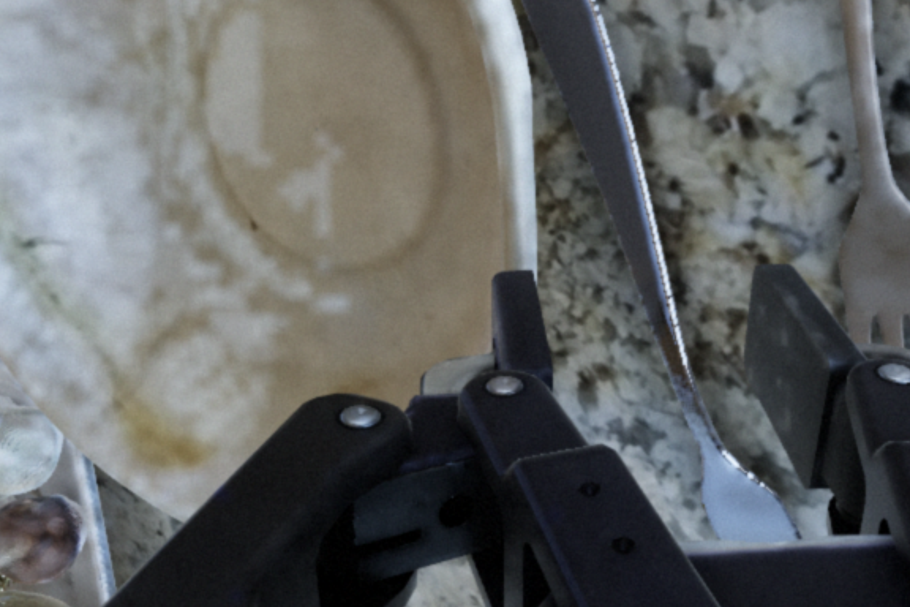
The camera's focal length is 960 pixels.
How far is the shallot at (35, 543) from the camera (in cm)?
38.0
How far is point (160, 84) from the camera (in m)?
0.291
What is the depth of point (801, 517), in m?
0.244
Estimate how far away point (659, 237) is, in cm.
23.0
